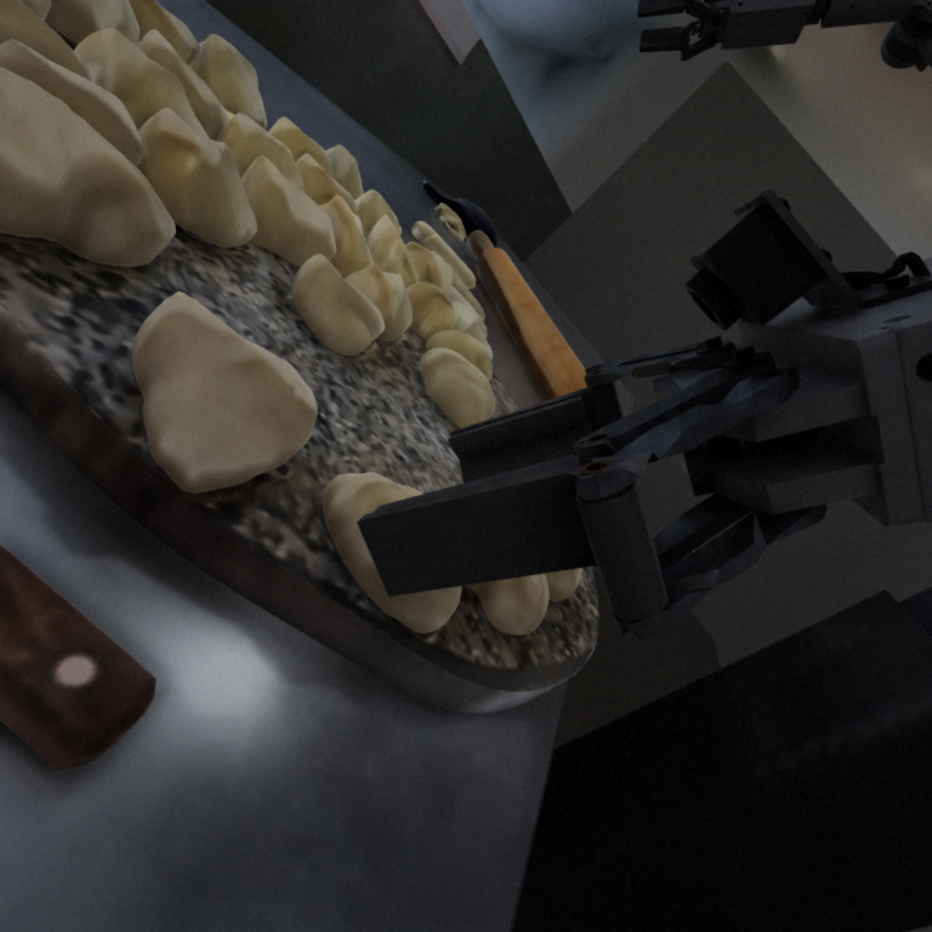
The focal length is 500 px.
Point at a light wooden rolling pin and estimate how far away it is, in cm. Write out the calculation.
Position in the image: (535, 334)
Edges: (504, 323), (541, 303)
Size in pixels = √((541 − 504)² + (323 − 303)²) = 42 px
Actual size ≈ 6.2 cm
Distance from the camera = focal length × actual size ÷ size in pixels = 500 × 6.2 ÷ 42 = 73.8 cm
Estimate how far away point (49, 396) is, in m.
0.136
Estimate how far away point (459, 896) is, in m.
0.147
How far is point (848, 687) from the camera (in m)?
0.347
